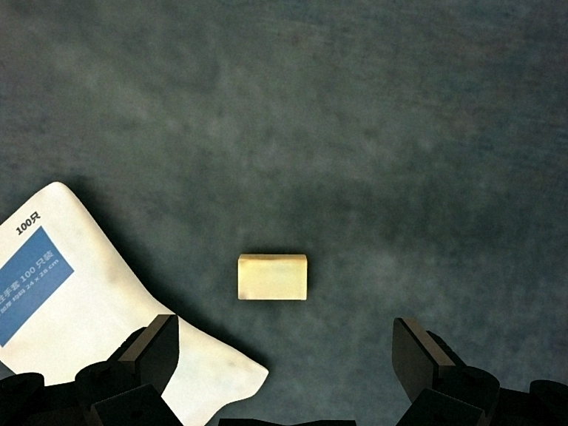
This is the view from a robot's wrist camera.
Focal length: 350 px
Test item: indicate whether the spot at pixel <392, 383> is located left or right of the gripper.

right

From fingertips to the small block at <282, 281>, what's the distance (cm)? A rough figure will do. Write numbers in words.

six centimetres

How far is the spot at pixel <341, 83> in front of your fingers, counting only the direction they point (cm)? A rough figure will do. Write numbers in words.

eight centimetres

For the spot at pixel <392, 383>, give the up-or-down offset from the gripper's boresight in the wrist image. (Unit: cm) A rough figure will do. Write numbers in words.

seven centimetres down

I need to line up with the spot at pixel <525, 123>. How far sideways (cm)? A rough figure will do. Write numbers in words.

fifteen centimetres to the right

